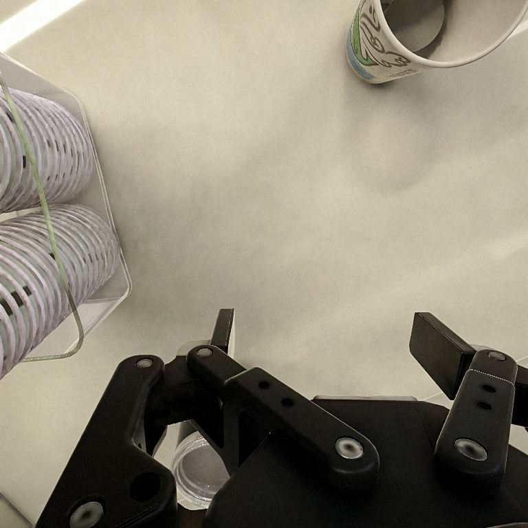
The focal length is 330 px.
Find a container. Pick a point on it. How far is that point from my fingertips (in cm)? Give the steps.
Where the fingertips would meet: at (319, 317), depth ≈ 16.9 cm
Container: at (49, 112), depth ≈ 23.0 cm
Forward = object depth - fingertip depth = 23.0 - 16.9 = 6.1 cm
Right of the fingertips ≈ -18.0 cm
Down from the fingertips ≈ -13.5 cm
Straight-line distance = √(forward² + right² + down²) = √(6.1² + (-18.0)² + (-13.5)²) = 23.3 cm
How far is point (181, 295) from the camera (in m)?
0.345
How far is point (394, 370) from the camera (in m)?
0.381
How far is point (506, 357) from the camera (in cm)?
11.0
